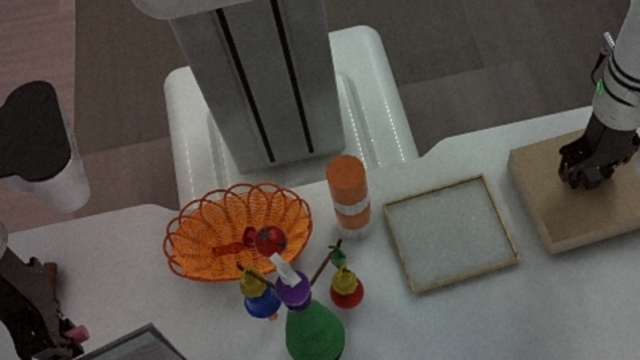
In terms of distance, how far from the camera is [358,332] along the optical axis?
0.82 m

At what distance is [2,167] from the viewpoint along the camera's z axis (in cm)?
45.0

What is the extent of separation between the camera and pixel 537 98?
1.80m

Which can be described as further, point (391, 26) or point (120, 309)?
point (391, 26)

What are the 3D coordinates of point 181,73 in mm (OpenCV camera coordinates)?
(-302, -233, 1581)

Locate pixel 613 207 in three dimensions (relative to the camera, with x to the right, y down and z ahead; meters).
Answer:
(0.339, 0.032, 0.810)

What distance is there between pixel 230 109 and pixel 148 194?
2.219 ft

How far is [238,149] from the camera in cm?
131.5

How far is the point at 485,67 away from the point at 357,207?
3.868ft

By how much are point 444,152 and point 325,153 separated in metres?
0.50

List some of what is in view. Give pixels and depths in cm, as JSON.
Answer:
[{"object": "shallow square tray", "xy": [459, 238], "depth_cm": 85.1}, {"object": "orange basket", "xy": [289, 223], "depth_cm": 88.2}, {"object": "star", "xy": [294, 278], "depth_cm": 58.7}, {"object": "ball", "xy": [344, 300], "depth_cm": 78.8}, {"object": "orange lid", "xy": [342, 172], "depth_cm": 76.5}, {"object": "container", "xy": [352, 225], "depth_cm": 83.4}]

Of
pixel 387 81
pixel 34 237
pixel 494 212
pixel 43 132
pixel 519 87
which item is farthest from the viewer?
pixel 519 87

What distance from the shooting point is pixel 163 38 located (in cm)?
203.4

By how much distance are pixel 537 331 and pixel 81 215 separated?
130.6 centimetres

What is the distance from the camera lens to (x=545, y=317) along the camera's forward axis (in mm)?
800

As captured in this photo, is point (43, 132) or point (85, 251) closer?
point (43, 132)

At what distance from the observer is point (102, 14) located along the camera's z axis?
210.2 cm

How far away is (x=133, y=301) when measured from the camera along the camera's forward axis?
87.0cm
